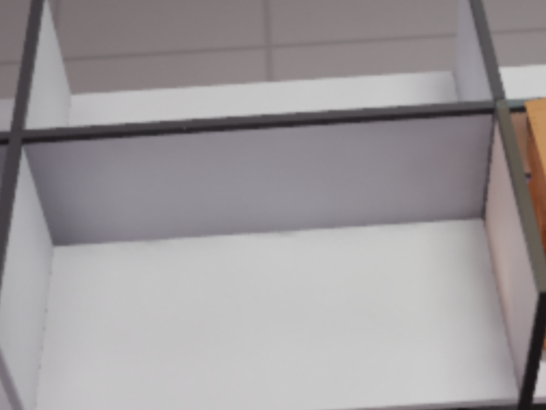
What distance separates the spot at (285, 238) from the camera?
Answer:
2.72 m.
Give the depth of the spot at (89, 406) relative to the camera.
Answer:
2.44 m.
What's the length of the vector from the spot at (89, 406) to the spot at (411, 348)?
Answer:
0.68 m.
